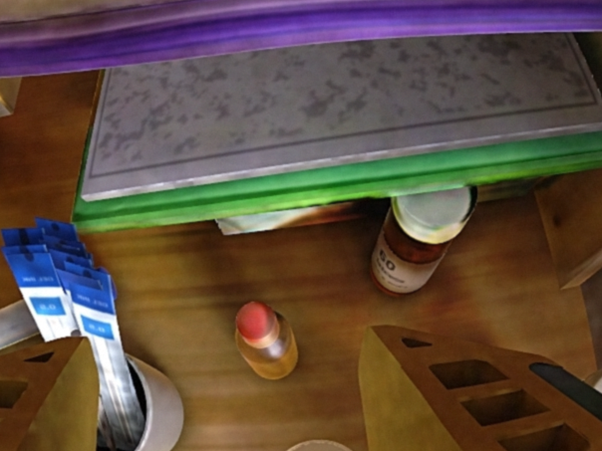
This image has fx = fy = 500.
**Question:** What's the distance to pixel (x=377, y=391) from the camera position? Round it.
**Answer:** 9 cm.

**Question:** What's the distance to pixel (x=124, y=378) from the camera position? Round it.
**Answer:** 23 cm.

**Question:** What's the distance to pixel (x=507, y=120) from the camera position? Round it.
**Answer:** 23 cm.

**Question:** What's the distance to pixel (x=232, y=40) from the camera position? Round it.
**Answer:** 13 cm.

